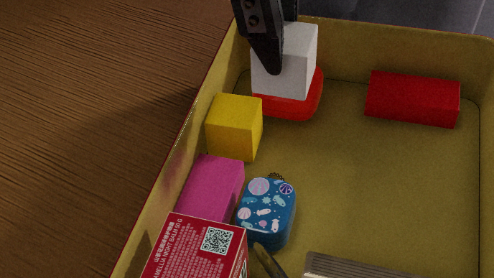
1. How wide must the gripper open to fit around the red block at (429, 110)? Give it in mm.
34 mm
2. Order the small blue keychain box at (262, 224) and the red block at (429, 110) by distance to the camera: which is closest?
the small blue keychain box
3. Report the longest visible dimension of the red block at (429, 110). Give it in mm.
60 mm
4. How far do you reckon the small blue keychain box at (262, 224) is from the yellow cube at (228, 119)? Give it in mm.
76 mm
